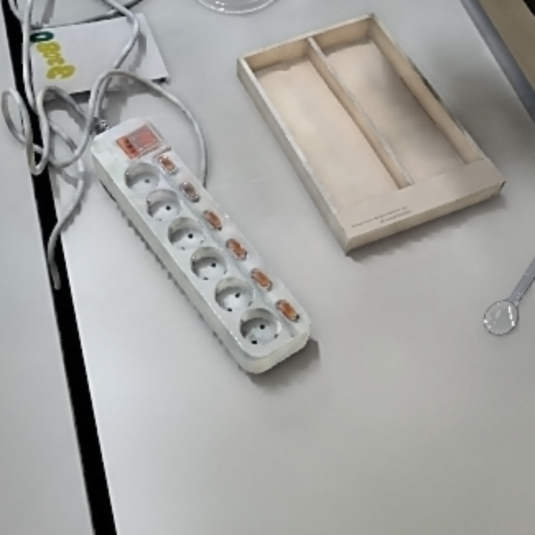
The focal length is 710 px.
Q: Quick check: the white power strip wider than 50 mm?
A: Yes
Q: Between the white power strip at 232,303 and the wooden tray at 371,104, what's the distance, in mm?
A: 324 mm
